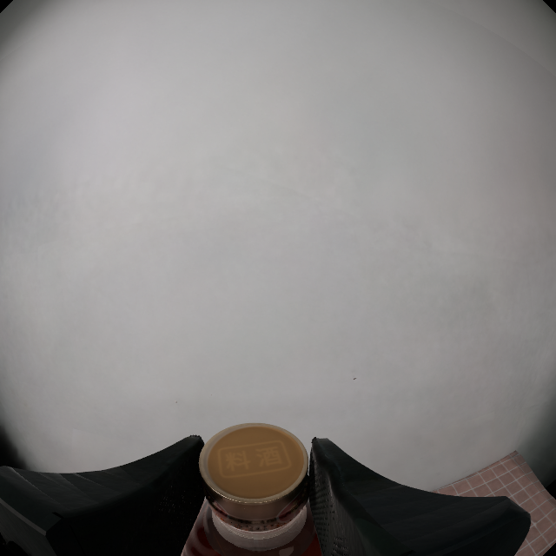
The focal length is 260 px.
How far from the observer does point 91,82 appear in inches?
10.39

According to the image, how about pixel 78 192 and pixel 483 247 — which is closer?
pixel 78 192

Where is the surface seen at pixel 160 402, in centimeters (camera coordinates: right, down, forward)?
(-18.0, 19.1, 34.7)

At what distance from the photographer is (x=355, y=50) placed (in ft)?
0.91

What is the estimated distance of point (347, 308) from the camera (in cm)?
33.6

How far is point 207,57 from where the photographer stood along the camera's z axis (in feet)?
0.90

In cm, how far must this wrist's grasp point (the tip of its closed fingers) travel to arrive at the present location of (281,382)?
28.3

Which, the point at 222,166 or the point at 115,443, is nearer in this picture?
the point at 222,166

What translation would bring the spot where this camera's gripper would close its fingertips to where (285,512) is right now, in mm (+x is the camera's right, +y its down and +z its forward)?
(10, 1, -23)

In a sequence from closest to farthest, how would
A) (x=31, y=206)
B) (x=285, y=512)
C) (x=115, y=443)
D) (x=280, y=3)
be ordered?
(x=285, y=512), (x=280, y=3), (x=31, y=206), (x=115, y=443)

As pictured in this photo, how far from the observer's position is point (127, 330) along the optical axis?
32.7 cm

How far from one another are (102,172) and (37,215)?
0.15 metres

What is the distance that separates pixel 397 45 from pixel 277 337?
0.49 metres

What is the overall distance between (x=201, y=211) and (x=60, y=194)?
0.24 metres

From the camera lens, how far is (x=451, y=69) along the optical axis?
11.16 inches

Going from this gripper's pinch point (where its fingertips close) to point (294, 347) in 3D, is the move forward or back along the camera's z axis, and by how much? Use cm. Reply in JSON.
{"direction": "forward", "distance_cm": 26.4}

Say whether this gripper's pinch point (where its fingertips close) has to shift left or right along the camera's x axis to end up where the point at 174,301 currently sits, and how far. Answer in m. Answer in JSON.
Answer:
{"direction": "left", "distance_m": 0.127}

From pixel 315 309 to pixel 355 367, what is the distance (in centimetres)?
10.7

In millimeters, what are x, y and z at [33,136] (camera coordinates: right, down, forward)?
(-422, -243, 269)

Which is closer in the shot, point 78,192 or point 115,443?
point 78,192

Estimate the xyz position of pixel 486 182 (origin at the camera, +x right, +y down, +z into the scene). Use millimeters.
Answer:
(341, -156, 317)

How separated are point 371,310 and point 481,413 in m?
0.39

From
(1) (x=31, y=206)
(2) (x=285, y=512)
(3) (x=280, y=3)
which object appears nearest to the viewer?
(2) (x=285, y=512)

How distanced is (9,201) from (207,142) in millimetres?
393

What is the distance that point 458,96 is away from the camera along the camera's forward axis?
0.961 feet

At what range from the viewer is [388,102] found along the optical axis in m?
0.29

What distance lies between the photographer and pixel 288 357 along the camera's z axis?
1.125 ft
